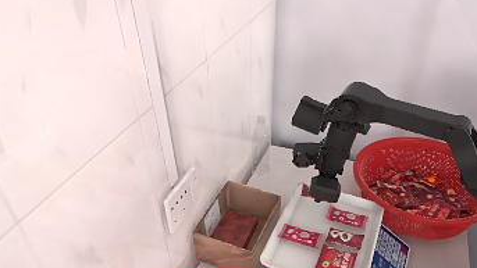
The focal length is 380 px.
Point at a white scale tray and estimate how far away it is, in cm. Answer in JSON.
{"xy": [299, 213], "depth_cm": 94.6}
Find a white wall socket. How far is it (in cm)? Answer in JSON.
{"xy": [181, 208], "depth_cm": 77.7}
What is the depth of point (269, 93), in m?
1.25
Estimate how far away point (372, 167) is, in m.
1.14
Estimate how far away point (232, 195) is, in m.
1.05
